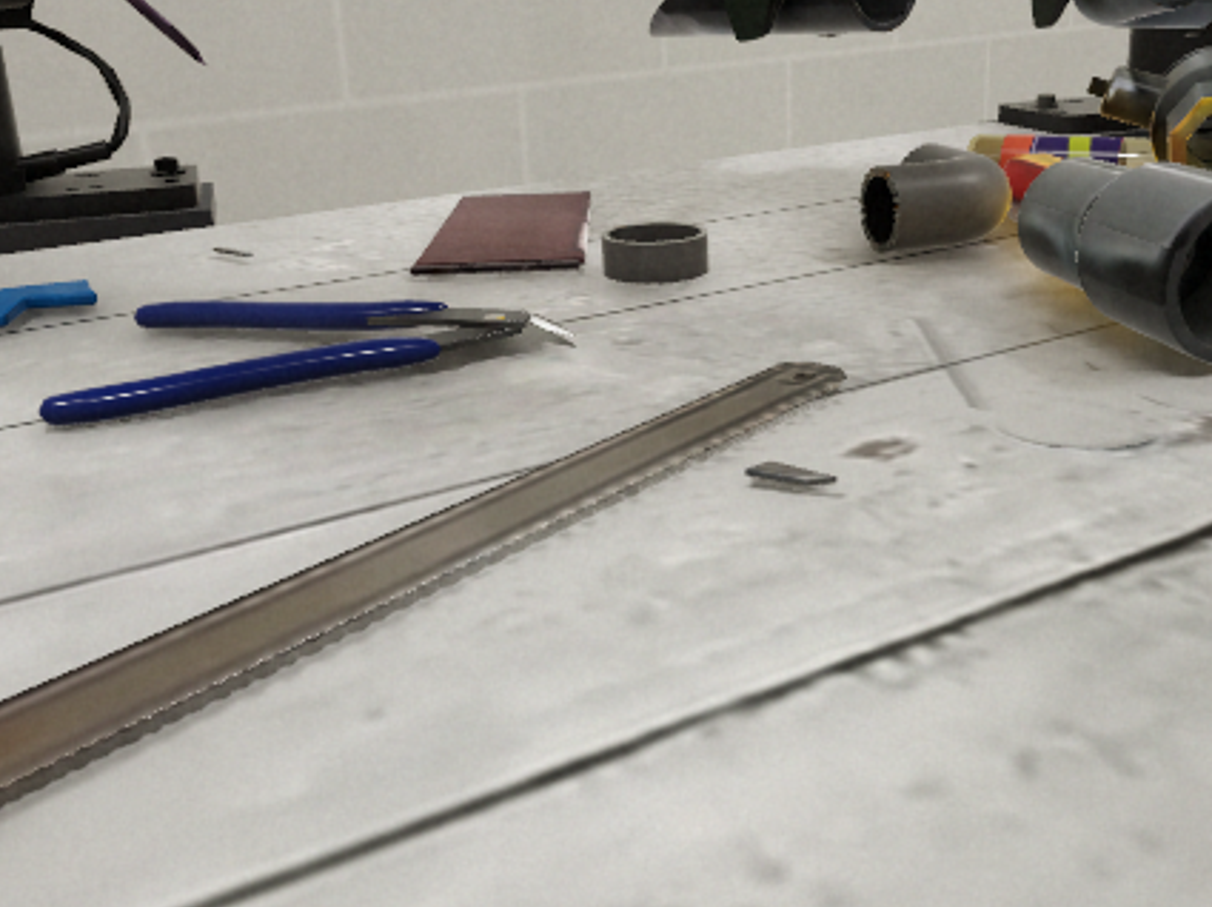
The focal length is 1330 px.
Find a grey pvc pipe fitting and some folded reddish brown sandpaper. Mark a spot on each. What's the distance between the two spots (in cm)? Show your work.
Grey pvc pipe fitting: at (891, 215), depth ≈ 44.2 cm
Folded reddish brown sandpaper: at (460, 238), depth ≈ 44.9 cm
Gap across the image ≈ 14.5 cm
Depth gap = 44.9 - 44.2 = 0.7 cm
Total distance = sqrt(gap across the image^2 + depth gap^2) = sqrt(14.5^2 + 0.7^2) = 14.5 cm
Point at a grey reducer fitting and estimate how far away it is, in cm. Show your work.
Location: (1147, 266)
Edge pixels: (1150, 336), (1192, 165)
Apparent size = sqrt((1192 - 1150)^2 + (336 - 165)^2) = 176 px
Physical size ≈ 4.1 cm
Depth = focal length * physical size / apparent size = 1330 * 4.1 / 176 = 31.0 cm
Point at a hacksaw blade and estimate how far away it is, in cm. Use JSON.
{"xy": [69, 711], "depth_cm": 17.6}
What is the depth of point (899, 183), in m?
0.417
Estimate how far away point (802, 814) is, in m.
0.155
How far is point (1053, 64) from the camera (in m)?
1.505
